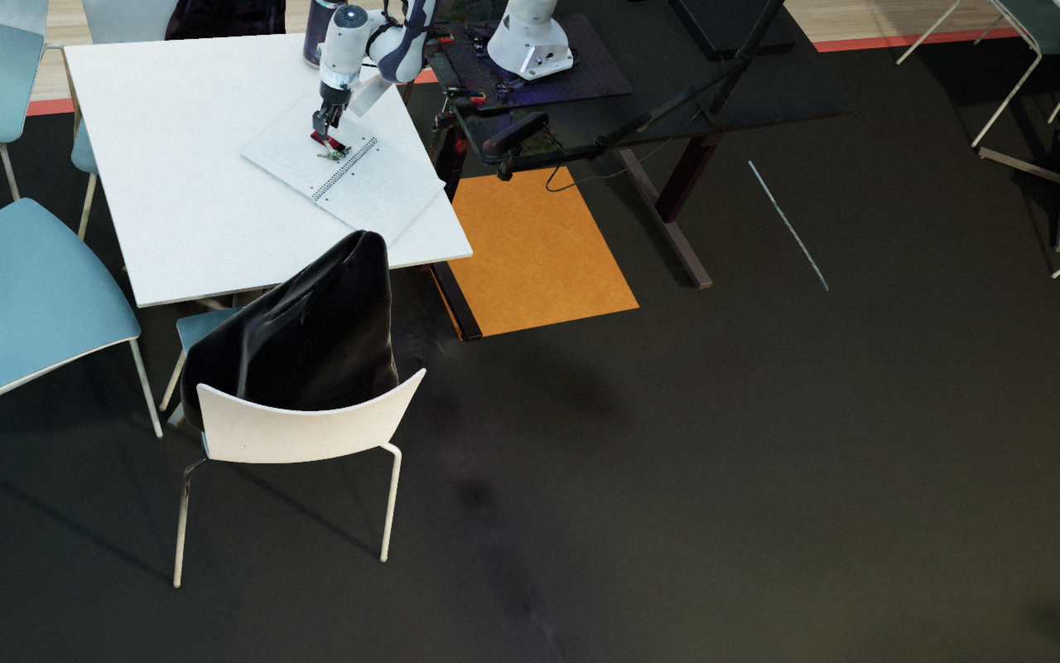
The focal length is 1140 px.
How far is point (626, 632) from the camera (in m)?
3.00
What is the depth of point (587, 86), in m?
2.93
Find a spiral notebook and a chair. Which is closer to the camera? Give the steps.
Spiral notebook: at (368, 200), depth: about 264.0 cm
Chair: at (334, 437), depth: about 239.4 cm
Compare the depths: 239.4 < 264.0
Closer: chair
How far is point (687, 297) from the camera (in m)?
3.75
